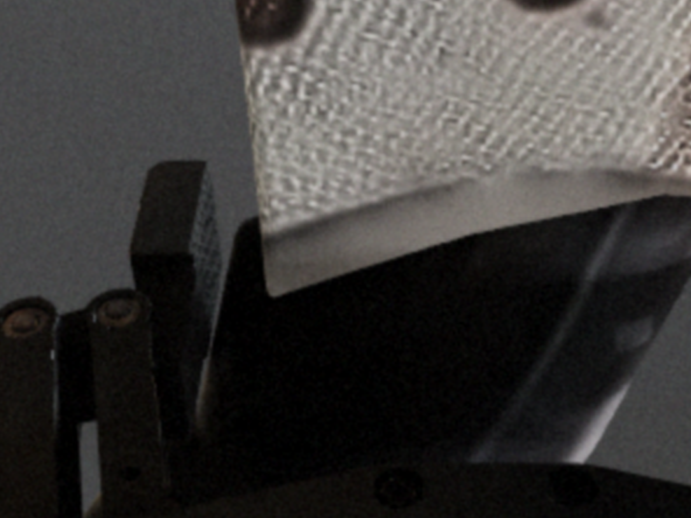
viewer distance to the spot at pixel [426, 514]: 0.116 metres
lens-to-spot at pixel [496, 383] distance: 0.150 metres
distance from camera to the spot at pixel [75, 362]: 0.142 metres
